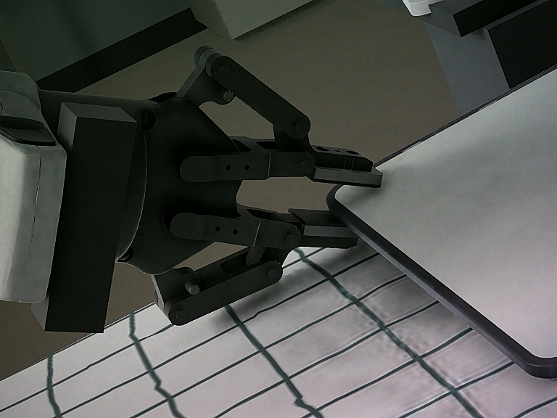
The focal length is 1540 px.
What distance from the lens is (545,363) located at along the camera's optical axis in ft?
1.857

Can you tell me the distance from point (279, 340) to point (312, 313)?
2.2 cm

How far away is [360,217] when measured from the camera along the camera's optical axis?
2.375 feet

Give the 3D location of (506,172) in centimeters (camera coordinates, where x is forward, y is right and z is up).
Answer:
(70.7, 10.4, 1.7)

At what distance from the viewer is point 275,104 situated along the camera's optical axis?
0.707 m

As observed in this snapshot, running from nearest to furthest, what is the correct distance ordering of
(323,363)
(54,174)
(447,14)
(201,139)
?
(54,174) → (323,363) → (201,139) → (447,14)

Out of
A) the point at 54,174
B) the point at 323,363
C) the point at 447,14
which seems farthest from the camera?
the point at 447,14

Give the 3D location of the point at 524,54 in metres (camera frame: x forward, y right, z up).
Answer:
(1.004, 0.160, 0.101)

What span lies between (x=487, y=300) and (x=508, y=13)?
1.392ft

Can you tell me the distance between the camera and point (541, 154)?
709 millimetres

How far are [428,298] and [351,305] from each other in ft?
0.136

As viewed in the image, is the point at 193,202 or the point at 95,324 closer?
the point at 95,324

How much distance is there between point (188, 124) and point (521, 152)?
0.510 ft

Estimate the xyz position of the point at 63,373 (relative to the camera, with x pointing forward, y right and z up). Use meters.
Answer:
(0.759, -0.106, -0.081)

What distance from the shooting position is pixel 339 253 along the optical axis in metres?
0.756

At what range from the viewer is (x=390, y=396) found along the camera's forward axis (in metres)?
0.606

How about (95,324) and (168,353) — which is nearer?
(95,324)

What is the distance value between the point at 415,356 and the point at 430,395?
3.5 centimetres

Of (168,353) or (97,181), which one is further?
(168,353)

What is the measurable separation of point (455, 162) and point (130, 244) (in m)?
0.163

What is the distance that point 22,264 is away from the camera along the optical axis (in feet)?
1.983

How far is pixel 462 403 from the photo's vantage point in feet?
1.902

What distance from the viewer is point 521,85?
2.558ft
